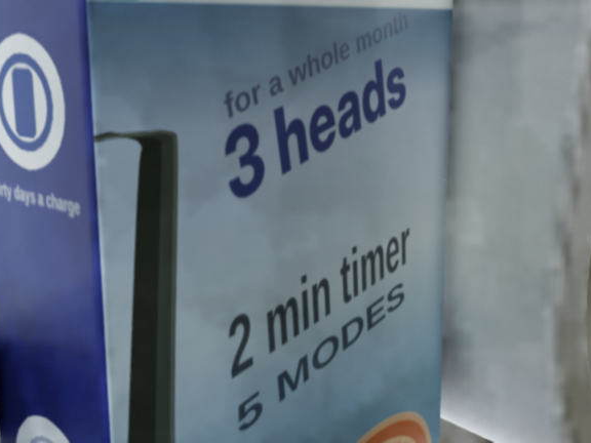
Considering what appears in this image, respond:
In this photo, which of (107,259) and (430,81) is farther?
(430,81)

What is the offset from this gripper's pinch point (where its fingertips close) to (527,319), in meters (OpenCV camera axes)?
(0.034, -0.002, 0.039)

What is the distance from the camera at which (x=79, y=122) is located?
87 mm

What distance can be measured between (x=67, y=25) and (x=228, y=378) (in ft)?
0.15

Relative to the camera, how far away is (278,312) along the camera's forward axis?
0.12 m

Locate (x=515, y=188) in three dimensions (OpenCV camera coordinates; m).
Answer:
(0.037, -0.006, 0.150)

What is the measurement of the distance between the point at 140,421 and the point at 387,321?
0.06 metres

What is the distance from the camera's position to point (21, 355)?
103mm

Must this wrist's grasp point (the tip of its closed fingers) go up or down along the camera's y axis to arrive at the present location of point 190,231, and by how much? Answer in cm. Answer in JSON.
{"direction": "up", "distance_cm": 1.7}

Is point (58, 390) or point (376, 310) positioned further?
point (376, 310)

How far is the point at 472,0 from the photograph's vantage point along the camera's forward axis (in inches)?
5.99

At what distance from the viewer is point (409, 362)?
6.12 inches

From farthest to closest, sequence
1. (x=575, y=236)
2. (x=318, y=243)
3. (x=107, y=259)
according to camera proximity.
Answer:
1. (x=575, y=236)
2. (x=318, y=243)
3. (x=107, y=259)

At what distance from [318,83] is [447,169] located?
4.8 centimetres

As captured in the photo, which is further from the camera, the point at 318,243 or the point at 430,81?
the point at 430,81

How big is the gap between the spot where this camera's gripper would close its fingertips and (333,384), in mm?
21

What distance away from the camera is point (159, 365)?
98mm

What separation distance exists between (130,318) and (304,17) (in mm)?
46

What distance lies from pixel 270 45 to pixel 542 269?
6.5 centimetres

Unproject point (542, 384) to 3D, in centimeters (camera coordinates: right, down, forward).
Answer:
(4.3, 2.8, 15.6)

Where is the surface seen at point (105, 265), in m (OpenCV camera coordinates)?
(-0.019, 0.004, 0.089)

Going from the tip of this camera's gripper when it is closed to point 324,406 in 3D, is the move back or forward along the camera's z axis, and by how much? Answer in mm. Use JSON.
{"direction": "forward", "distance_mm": 18}

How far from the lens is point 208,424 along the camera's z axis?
4.22 inches

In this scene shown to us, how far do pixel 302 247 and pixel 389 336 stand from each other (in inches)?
1.33

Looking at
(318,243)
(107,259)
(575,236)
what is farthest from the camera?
(575,236)

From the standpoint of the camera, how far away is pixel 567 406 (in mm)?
158

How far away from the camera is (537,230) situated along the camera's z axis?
148 mm
